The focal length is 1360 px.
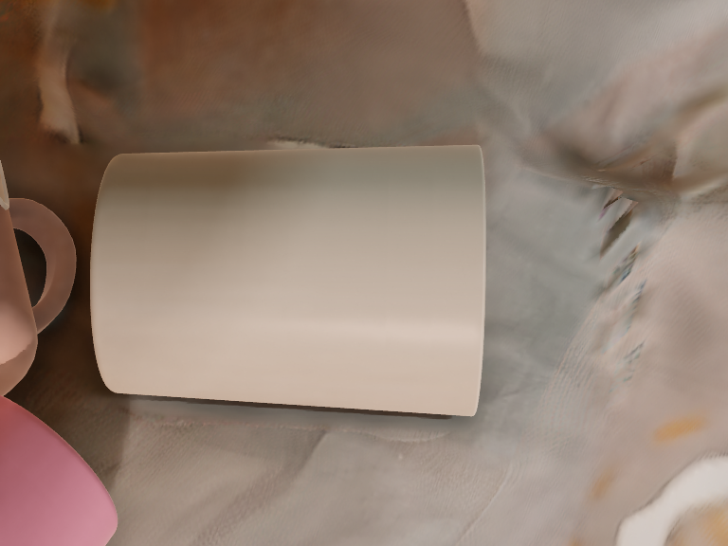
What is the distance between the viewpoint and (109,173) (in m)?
0.392

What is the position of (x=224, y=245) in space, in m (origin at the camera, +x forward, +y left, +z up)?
(0.377, 0.039, 0.008)

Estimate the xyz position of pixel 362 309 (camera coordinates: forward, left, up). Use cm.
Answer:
(37.5, 0.0, -1.0)

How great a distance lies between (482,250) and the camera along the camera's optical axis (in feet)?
1.222

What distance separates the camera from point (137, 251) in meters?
0.378

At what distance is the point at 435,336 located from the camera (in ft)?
1.232

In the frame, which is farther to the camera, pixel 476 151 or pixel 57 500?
pixel 476 151

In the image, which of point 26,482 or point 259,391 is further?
point 259,391

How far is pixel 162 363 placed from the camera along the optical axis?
1.270 feet

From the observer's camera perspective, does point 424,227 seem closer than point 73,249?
Yes

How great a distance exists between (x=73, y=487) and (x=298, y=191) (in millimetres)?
103

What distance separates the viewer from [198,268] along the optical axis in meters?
0.377

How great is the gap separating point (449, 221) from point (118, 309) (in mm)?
96

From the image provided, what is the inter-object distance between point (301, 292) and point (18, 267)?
0.292 feet

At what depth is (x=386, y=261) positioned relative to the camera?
37.4cm

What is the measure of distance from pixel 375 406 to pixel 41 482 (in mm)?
98

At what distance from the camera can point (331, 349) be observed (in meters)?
0.380
